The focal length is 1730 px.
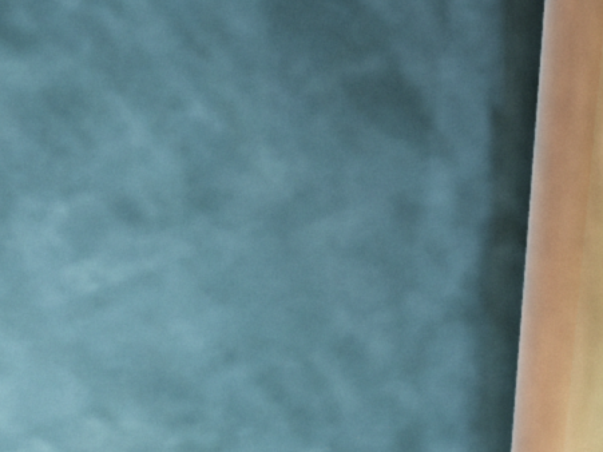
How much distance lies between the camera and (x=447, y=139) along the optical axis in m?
0.202

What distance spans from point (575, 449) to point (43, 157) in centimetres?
7.0

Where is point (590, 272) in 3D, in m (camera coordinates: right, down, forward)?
(0.031, 0.005, 0.185)

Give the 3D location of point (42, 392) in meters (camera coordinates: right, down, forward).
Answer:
(-0.033, 0.021, 0.221)

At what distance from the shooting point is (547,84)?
0.594 ft

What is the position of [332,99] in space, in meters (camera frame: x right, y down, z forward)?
(0.004, -0.015, 0.199)

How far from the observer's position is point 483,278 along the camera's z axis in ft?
0.700

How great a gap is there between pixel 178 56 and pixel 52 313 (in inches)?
1.55

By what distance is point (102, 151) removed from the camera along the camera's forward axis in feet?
0.662

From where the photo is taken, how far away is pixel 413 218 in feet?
0.683

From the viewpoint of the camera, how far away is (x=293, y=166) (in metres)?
0.204

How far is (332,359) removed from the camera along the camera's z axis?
0.219 meters

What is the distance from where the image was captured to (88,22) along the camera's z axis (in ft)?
0.631

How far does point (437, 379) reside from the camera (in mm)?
222
